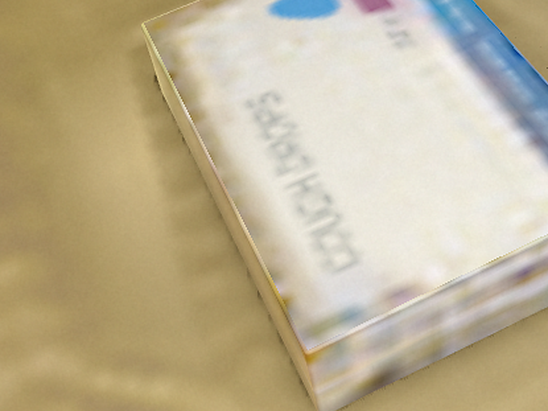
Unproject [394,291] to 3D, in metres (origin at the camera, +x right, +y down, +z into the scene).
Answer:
(0.022, 0.016, 0.207)

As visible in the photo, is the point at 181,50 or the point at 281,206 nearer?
the point at 281,206

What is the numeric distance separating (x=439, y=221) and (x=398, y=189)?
11 mm

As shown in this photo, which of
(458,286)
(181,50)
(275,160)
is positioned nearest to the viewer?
(458,286)

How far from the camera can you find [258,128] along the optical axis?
0.238 m

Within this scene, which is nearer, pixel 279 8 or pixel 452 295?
pixel 452 295

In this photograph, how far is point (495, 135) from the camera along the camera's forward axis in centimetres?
22.6

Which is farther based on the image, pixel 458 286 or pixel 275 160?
pixel 275 160

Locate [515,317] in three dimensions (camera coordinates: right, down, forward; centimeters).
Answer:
(4.8, 2.2, 22.5)

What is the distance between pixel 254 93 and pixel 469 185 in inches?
2.09

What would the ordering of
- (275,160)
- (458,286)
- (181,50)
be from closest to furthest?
(458,286) → (275,160) → (181,50)

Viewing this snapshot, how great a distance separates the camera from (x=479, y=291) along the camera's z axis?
0.697ft

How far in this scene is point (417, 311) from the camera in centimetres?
20.8

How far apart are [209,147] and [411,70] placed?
0.046 meters

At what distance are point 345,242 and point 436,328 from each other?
24mm

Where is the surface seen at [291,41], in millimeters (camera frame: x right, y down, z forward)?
(4, -37, 252)

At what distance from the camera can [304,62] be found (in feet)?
0.813

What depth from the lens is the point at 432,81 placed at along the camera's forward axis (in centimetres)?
23.8

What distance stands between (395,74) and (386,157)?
0.023m

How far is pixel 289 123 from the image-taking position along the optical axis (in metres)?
0.237

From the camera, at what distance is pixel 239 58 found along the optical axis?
0.252 m

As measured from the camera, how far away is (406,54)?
0.801 feet

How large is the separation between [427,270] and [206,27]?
8.6 cm
